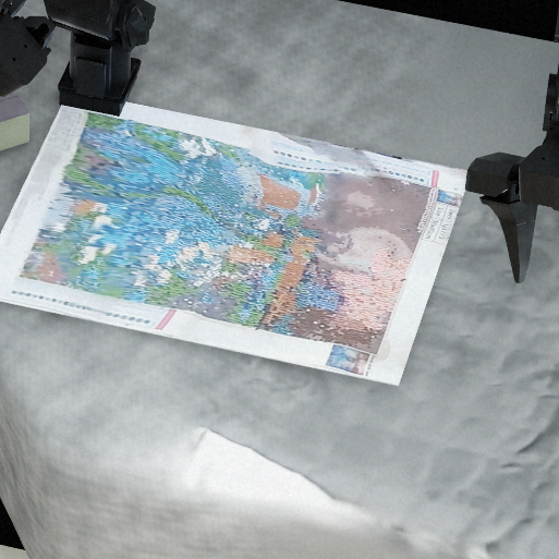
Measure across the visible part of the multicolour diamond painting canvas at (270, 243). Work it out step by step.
Actual size ≈ 38.6 cm
Opposite edges: (20, 190), (434, 278)
Size in pixels = √((434 - 20)² + (278 - 190)²) = 423 px
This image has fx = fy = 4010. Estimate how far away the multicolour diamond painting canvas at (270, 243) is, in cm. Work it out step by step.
Distance from the camera = focal length · actual size / size in pixels = 4010 · 38.6 / 423 = 365.9 cm
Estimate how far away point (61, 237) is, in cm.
361.0
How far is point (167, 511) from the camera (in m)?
3.419
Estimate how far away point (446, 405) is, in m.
3.462
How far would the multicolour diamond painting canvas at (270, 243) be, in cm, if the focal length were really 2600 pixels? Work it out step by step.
Distance from the camera = focal length · actual size / size in pixels = 2600 · 38.6 / 423 = 237.3 cm
